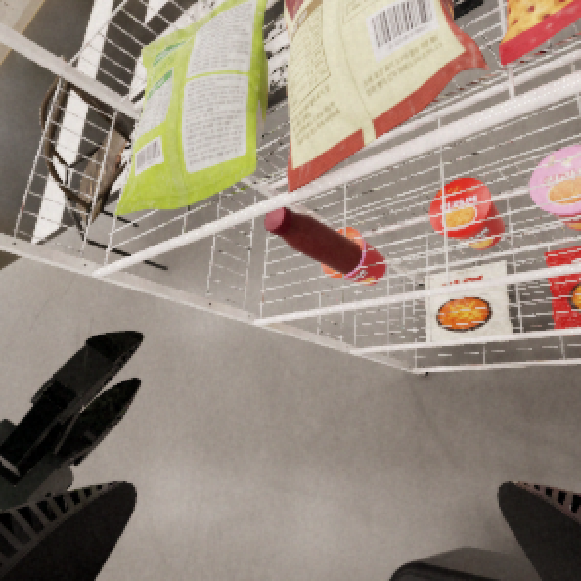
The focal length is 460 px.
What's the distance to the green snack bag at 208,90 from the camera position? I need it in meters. 0.38 meters
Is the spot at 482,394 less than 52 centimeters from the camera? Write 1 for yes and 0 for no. 0
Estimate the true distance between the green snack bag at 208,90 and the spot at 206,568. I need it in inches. 62 inches
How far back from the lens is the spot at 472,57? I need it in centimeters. 23 centimeters
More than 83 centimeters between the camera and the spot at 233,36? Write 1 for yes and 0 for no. 0
